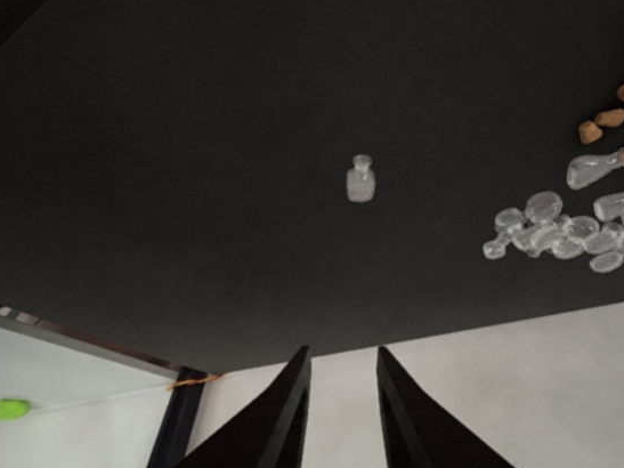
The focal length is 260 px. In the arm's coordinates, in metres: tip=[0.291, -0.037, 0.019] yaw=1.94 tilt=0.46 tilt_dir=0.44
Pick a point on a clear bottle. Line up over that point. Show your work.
Clear bottle: pixel (365, 182)
Going straight down, the gripper lands at: (337, 201)
Error right in the picture ≈ 0.016 m
Error up in the picture ≈ 0.024 m
Picture right, in the arm's axes = (cos(yaw), sin(yaw)) = (cos(1.94), sin(1.94)) = (-0.361, 0.933)
Picture up, in the arm's axes = (-sin(yaw), cos(yaw)) = (-0.933, -0.361)
Move = error right · picture right + error up · picture up = 0.016 · (-0.361, 0.933) + 0.024 · (-0.933, -0.361) = (-0.028, 0.006) m
Target = tip + move = (0.291, -0.037) + (-0.028, 0.006) = (0.263, -0.031) m
Distance to move = √((-0.028)² + 0.006²) = 0.029 m
Lined up before the move (within 0.02 m)? 0.029 ≥ 0.02, so no
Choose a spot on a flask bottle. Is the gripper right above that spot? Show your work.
Flask bottle: pixel (605, 163)
Going straight down, the gripper lands at: (337, 201)
Error right in the picture ≈ 0.148 m
Error up in the picture ≈ 0.027 m
Picture right, in the arm's axes = (cos(yaw), sin(yaw)) = (cos(1.94), sin(1.94)) = (-0.361, 0.933)
Picture up, in the arm's axes = (-sin(yaw), cos(yaw)) = (-0.933, -0.361)
Move = error right · picture right + error up · picture up = 0.148 · (-0.361, 0.933) + 0.027 · (-0.933, -0.361) = (-0.079, 0.128) m
Target = tip + move = (0.291, -0.037) + (-0.079, 0.128) = (0.212, 0.091) m
Distance to move = √((-0.079)² + 0.128²) = 0.150 m
Lined up (within 0.02 m)? 0.150 ≥ 0.02, so no
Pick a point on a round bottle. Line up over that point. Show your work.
Round bottle: pixel (574, 230)
Going straight down, the gripper lands at: (337, 201)
Error right in the picture ≈ 0.161 m
Error up in the picture ≈ -0.021 m
Picture right, in the arm's axes = (cos(yaw), sin(yaw)) = (cos(1.94), sin(1.94)) = (-0.361, 0.933)
Picture up, in the arm's axes = (-sin(yaw), cos(yaw)) = (-0.933, -0.361)
Move = error right · picture right + error up · picture up = 0.161 · (-0.361, 0.933) + (-0.021) · (-0.933, -0.361) = (-0.039, 0.158) m
Target = tip + move = (0.291, -0.037) + (-0.039, 0.158) = (0.252, 0.121) m
Distance to move = √((-0.039)² + 0.158²) = 0.163 m
Lined up before the move (within 0.02 m)? 0.163 ≥ 0.02, so no
